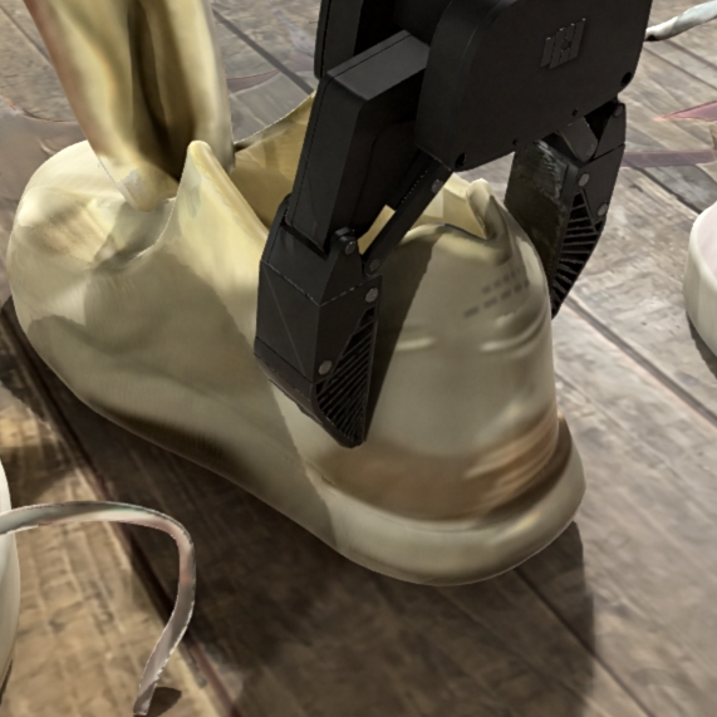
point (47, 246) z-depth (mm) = 540
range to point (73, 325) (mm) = 530
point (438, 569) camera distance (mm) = 436
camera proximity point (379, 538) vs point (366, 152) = point (366, 152)
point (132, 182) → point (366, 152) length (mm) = 181
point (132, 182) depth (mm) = 512
